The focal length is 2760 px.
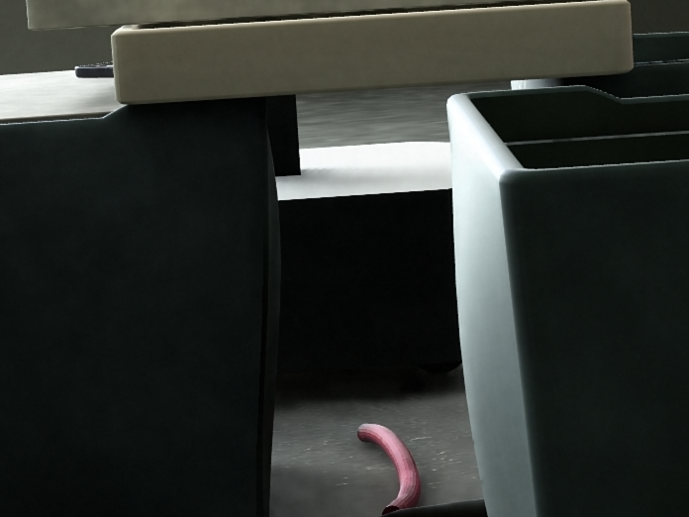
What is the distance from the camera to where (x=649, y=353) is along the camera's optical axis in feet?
5.425

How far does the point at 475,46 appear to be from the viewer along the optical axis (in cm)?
231.5

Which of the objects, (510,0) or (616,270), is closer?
(616,270)

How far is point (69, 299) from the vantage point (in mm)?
2377

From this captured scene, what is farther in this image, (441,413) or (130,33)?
(441,413)

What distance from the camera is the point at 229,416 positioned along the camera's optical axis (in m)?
2.426

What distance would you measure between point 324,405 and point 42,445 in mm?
925

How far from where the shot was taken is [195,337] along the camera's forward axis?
7.892 ft

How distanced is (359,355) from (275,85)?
39.97 inches

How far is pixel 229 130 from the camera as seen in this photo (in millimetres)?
2380

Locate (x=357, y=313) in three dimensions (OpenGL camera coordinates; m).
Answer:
(0.016, -0.066, -3.292)

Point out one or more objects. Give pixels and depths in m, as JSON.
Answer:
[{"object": "pink cord", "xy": [384, 434], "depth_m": 2.962}]

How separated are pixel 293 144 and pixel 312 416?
43.9 cm

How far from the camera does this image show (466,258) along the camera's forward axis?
74.84 inches

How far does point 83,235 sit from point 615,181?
826 millimetres

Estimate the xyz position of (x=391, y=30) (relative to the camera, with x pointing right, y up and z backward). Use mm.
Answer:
(39, 192, -2314)

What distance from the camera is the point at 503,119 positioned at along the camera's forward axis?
223.8cm

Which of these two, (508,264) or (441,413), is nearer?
(508,264)
